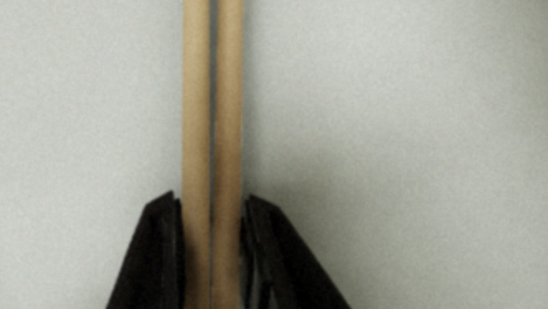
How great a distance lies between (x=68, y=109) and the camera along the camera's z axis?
0.444 feet

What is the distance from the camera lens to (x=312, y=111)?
152 millimetres

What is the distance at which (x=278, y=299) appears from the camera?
0.089 meters

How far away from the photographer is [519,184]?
165mm

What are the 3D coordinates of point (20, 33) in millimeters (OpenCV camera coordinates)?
(-74, -35, 133)

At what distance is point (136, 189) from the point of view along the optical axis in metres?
0.139

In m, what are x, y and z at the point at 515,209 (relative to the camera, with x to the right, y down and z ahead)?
(0.069, 0.017, 0.165)

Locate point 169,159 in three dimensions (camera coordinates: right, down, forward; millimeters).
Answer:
(-32, 2, 142)

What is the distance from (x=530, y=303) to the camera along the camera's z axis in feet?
0.543

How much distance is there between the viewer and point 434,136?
160mm

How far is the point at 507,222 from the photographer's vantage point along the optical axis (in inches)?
6.47

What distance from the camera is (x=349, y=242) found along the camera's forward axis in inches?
6.04
